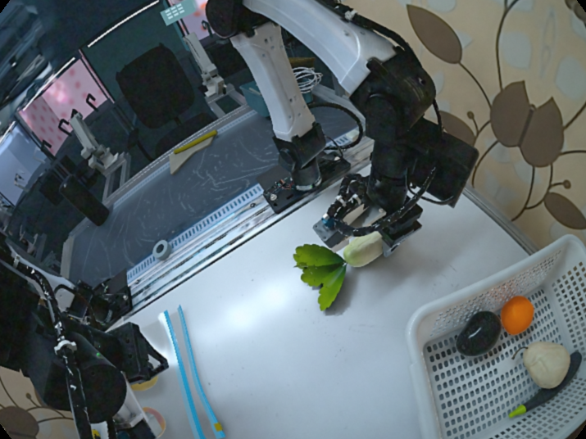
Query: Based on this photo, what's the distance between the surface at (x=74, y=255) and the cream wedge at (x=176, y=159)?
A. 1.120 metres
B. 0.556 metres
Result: B.
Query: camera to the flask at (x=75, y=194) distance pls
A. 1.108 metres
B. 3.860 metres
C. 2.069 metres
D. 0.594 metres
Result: D.
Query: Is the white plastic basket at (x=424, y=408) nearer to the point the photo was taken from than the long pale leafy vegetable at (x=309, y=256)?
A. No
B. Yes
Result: B.
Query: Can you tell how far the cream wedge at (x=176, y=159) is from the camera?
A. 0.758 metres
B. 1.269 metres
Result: A.
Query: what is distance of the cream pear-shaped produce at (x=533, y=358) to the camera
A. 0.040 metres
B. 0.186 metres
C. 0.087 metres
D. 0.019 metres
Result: B.
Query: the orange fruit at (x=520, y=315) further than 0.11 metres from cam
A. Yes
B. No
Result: A.
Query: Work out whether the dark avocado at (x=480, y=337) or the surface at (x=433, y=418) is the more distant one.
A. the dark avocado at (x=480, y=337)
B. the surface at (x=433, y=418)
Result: A.
